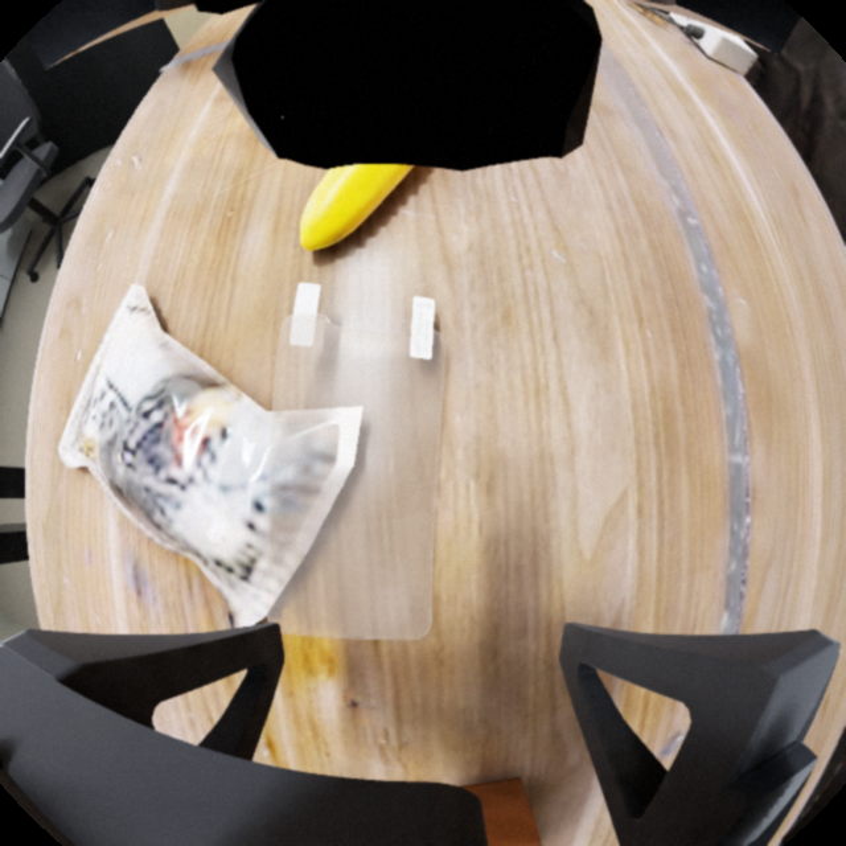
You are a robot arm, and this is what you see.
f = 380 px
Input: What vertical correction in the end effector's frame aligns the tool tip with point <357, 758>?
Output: down: 110 millimetres
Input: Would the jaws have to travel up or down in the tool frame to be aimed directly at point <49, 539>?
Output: down
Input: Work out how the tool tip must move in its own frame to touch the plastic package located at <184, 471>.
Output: left: 104 millimetres, up: 45 millimetres, forward: 47 millimetres
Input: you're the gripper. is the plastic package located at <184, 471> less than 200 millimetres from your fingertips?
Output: yep
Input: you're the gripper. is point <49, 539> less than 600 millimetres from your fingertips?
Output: yep
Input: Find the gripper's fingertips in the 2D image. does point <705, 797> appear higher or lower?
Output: lower
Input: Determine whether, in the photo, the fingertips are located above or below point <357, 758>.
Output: above
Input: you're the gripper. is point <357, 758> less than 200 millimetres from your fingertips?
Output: yep
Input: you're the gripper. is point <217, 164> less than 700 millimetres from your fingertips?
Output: yep
